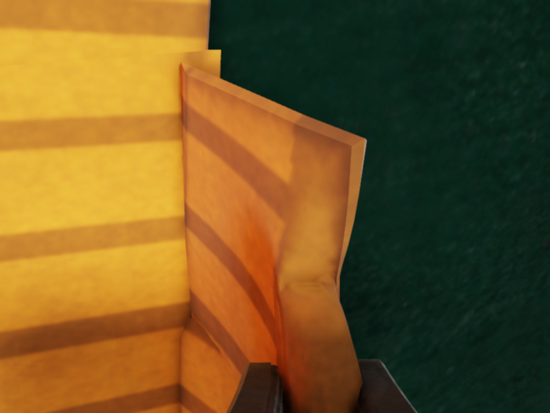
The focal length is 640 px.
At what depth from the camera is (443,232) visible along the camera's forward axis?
208mm

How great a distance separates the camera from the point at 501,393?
255 mm

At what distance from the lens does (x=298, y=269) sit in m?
0.112

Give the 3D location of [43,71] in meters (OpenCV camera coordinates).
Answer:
(-0.048, -0.028, 0.134)

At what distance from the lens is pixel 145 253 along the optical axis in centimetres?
16.0

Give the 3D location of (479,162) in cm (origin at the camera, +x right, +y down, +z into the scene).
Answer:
(6.5, -1.4, 20.2)

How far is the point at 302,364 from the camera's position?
4.09 inches

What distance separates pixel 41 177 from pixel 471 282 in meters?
0.148

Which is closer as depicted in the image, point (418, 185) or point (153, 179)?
point (153, 179)

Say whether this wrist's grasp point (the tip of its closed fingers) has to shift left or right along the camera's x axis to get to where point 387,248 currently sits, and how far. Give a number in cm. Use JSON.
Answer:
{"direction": "right", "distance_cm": 2.8}

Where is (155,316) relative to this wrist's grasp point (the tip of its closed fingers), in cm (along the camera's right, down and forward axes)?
(-3.9, -0.8, 4.7)

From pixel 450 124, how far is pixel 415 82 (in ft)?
0.065

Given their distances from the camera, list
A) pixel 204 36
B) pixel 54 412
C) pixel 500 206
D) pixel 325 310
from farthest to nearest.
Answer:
pixel 500 206 > pixel 54 412 > pixel 204 36 > pixel 325 310

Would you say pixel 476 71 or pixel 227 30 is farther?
pixel 476 71

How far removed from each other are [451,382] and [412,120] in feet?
0.357

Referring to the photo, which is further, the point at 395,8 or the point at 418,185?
the point at 418,185

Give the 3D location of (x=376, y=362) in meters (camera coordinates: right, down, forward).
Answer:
(0.018, 0.028, 0.116)

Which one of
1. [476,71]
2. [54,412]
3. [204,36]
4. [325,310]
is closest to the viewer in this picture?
[325,310]

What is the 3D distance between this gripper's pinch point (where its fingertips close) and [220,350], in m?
0.047

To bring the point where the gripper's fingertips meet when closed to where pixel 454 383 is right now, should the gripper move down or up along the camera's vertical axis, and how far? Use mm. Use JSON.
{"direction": "down", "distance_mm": 30}

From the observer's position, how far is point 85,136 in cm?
14.2

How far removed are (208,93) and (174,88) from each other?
16 millimetres

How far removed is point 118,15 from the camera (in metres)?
0.137

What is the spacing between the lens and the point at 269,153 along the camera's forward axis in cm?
11.8

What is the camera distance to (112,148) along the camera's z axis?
0.146 metres

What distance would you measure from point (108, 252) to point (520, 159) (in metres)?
0.135
